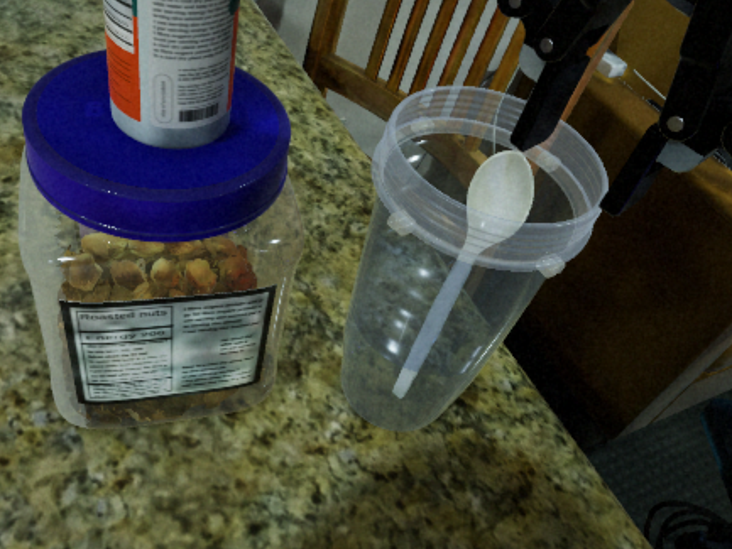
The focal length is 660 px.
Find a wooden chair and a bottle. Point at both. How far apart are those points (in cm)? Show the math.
Wooden chair: pixel (362, 86), depth ~ 115.4 cm
Bottle: pixel (163, 75), depth ~ 24.6 cm
Offset across the image ~ 29.5 cm
Depth offset = 115.4 - 24.6 = 90.8 cm
Distance = sqrt(offset across the image**2 + depth offset**2) = sqrt(29.5**2 + 90.8**2) = 95.5 cm
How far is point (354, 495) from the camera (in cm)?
37.5
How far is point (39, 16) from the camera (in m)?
0.64
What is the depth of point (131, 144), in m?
0.27
